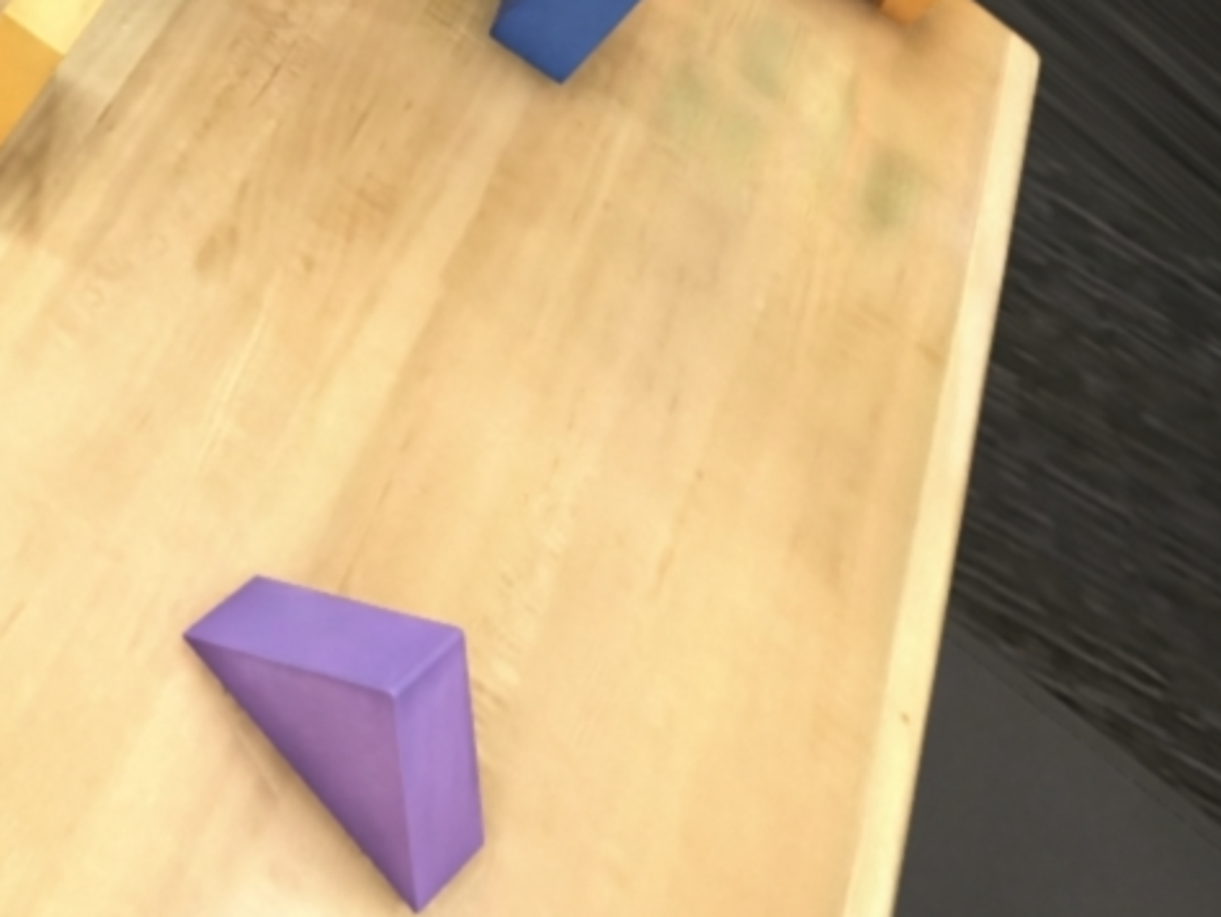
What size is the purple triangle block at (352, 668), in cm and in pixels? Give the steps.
Real span ≈ 9.4 cm
Opposite edges: (277, 579), (484, 825)
Span in pixels = √((484 − 277)² + (825 − 579)²) = 322 px
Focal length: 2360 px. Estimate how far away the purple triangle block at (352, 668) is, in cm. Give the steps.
Depth = focal length × real span ÷ span in pixels = 2360 × 9.4 ÷ 322 = 68.9 cm
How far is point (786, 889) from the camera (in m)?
0.753
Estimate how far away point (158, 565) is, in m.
0.695
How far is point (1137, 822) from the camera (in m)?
2.445
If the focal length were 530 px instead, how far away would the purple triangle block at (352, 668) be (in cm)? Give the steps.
Depth = focal length × real span ÷ span in pixels = 530 × 9.4 ÷ 322 = 15.5 cm
